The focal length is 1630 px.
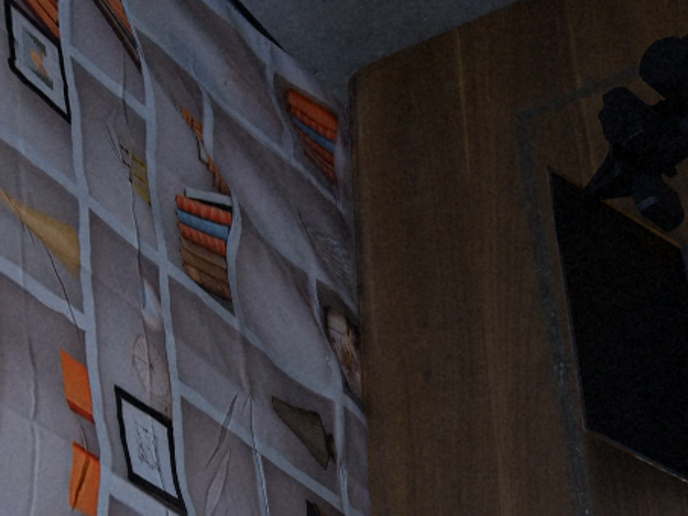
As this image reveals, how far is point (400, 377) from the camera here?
82.38 inches

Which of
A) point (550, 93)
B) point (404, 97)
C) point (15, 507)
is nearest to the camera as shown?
point (15, 507)

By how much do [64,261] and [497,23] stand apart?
100.2cm

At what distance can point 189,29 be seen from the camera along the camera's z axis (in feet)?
6.880

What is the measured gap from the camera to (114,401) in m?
1.547

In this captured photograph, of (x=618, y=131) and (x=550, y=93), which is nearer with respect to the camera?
(x=618, y=131)

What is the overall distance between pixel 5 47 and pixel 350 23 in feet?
2.801

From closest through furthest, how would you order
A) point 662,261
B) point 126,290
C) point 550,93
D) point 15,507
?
point 15,507, point 126,290, point 662,261, point 550,93

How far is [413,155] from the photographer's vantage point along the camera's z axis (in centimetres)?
230.9

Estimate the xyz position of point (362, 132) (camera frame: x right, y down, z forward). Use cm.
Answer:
(2.7, -18.3, 239.1)

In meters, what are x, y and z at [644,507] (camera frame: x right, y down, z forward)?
(0.334, 0.277, 1.806)

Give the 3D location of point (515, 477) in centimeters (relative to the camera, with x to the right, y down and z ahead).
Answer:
(20.2, 25.8, 191.6)

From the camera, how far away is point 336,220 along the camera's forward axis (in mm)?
2288

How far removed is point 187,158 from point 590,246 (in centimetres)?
47.5

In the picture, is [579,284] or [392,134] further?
[392,134]

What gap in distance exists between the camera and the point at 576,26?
7.508 feet

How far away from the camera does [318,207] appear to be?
2.248m

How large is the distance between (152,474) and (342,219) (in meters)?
0.826

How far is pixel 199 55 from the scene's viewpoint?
2.099 m

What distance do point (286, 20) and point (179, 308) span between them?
768mm

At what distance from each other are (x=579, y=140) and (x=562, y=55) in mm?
164

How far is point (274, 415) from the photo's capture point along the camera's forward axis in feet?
6.084

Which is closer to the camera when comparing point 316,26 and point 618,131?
point 618,131
